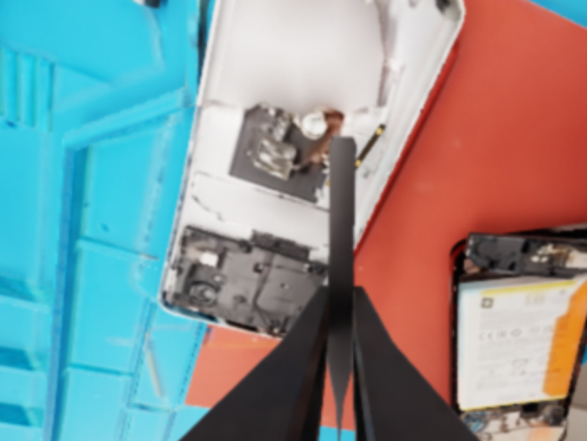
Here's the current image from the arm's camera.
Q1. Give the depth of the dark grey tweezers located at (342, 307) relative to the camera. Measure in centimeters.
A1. 10.4 cm.

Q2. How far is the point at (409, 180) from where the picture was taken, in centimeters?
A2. 12.6 cm.

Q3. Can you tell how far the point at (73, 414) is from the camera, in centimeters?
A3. 24.6 cm.

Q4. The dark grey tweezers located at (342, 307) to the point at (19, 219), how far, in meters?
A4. 0.152 m.

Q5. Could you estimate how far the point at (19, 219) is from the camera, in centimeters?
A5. 17.2 cm.

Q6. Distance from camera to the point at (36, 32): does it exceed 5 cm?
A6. Yes.

